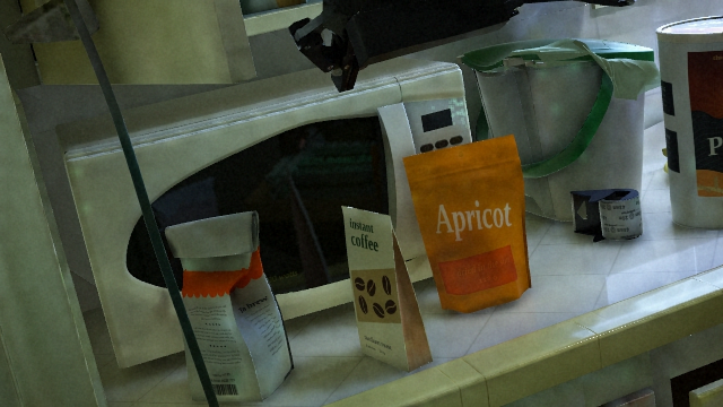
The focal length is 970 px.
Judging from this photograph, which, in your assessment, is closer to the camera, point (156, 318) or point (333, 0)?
point (333, 0)

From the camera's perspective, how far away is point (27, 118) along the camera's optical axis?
1258mm

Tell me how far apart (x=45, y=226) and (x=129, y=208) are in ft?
1.224

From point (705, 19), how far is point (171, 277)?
2.539 ft

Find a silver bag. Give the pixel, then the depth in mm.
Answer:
(228, 301), 956 mm

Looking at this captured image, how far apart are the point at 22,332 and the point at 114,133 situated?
44.2cm

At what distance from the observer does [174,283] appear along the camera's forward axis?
0.808 metres

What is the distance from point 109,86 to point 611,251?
2.154 ft

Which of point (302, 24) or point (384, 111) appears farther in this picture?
point (384, 111)

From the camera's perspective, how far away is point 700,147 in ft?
3.783

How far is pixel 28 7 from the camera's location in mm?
921

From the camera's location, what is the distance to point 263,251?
1.069 meters

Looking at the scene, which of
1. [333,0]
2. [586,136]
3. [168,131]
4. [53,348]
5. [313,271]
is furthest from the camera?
[586,136]

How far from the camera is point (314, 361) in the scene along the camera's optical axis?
102.2 centimetres

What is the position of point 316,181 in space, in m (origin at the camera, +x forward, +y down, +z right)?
(1.076, -0.024, -0.050)

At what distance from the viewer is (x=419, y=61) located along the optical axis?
118.8 centimetres

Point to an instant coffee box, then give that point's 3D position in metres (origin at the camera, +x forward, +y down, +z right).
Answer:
(381, 303), at (0.959, 0.099, 0.020)

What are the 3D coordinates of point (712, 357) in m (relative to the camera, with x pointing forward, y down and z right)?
(1.049, 0.167, 0.380)

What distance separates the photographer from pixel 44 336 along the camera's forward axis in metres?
0.659

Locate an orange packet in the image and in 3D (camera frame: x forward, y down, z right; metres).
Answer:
(460,188), at (1.056, -0.017, 0.108)

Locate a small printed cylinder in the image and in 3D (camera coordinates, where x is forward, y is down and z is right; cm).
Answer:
(624, 211), at (118.7, 1.0, 32.2)
